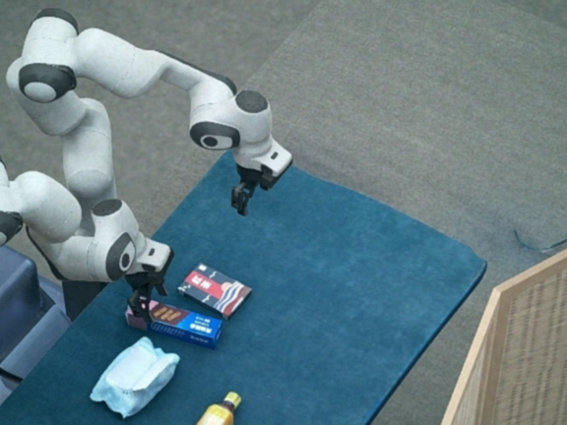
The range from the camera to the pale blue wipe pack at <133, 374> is 4.29 m.
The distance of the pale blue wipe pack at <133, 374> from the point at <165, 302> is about 0.27 m.
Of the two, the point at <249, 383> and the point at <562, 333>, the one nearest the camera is the point at <562, 333>.
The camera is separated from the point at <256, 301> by 4.50 m.
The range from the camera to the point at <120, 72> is 4.03 m.
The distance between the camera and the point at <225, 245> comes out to 4.61 m.
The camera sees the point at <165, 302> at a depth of 4.50 m.
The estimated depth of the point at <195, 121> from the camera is 4.18 m.
